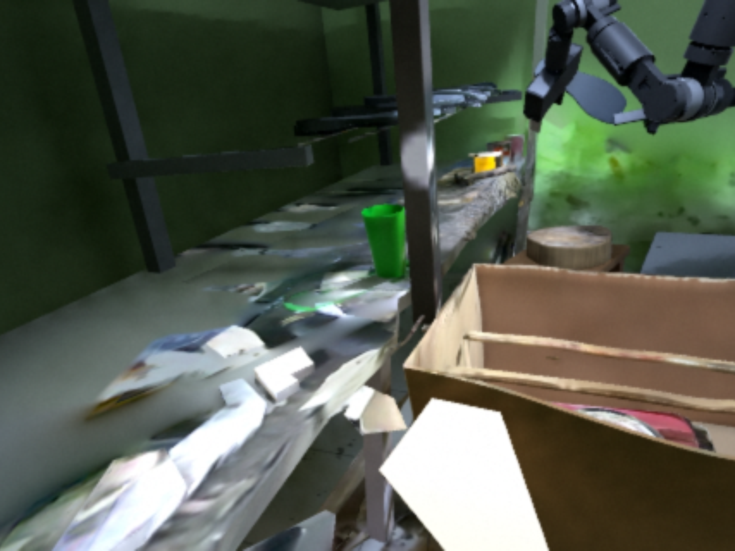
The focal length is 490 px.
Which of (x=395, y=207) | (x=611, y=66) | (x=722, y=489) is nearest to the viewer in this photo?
(x=722, y=489)

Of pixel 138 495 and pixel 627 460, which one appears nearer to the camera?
pixel 138 495

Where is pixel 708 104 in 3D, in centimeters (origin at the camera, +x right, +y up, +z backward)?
(57.4, 28.9, -86.0)

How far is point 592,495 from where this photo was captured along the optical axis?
564 mm

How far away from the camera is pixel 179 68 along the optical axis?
1.29 meters

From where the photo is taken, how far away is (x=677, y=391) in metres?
0.89

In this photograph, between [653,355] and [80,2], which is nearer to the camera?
[653,355]

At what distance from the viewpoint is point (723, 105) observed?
88.8 cm

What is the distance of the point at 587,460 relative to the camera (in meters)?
0.54

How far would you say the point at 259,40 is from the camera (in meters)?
1.64

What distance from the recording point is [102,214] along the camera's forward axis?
3.518 feet

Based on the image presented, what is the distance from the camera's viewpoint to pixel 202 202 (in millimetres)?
1388

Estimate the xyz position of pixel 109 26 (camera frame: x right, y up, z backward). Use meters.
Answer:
(-0.468, 0.450, -0.874)

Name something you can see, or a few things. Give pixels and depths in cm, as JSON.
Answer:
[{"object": "wooden stump", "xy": [558, 241], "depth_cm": 121.4}, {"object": "green tumbler", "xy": [388, 231], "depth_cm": 79.8}, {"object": "small white block", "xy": [291, 364], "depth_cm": 58.0}]

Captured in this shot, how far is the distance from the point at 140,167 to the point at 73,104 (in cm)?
27.2

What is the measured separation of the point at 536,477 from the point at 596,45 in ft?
2.55

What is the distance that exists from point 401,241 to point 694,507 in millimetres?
502

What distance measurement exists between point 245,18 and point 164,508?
1566 millimetres
